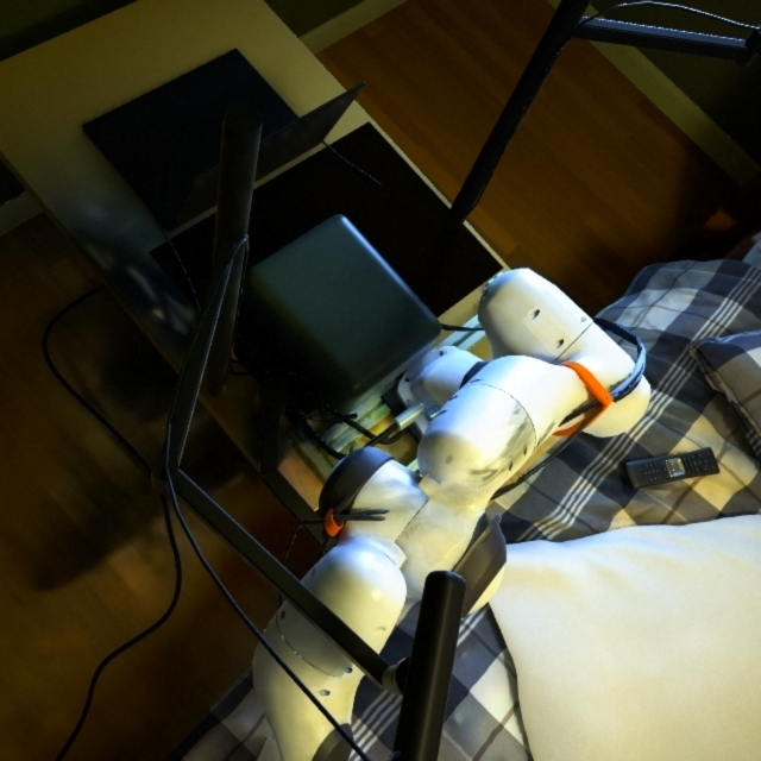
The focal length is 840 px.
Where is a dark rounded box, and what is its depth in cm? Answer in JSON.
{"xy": [337, 308], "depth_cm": 132.0}
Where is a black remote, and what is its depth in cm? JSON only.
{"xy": [690, 466], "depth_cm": 157.3}
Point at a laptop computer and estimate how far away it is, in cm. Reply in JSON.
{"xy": [180, 125], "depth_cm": 150.5}
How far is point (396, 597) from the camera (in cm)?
82.0
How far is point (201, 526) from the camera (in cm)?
198.8
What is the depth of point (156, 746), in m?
1.799
